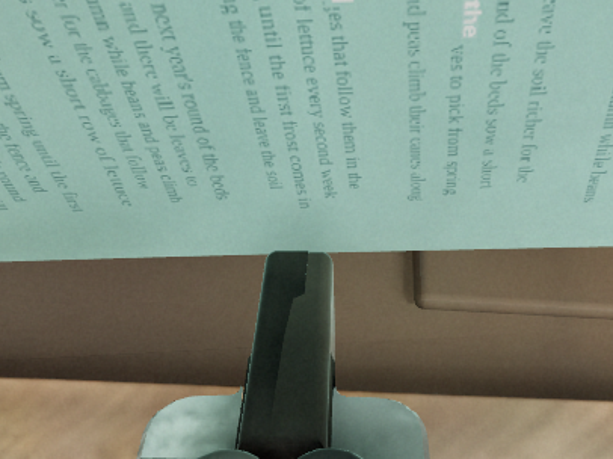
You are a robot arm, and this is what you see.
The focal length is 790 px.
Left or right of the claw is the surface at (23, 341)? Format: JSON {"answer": "left"}
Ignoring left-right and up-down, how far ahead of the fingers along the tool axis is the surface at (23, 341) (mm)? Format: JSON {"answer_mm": 60}
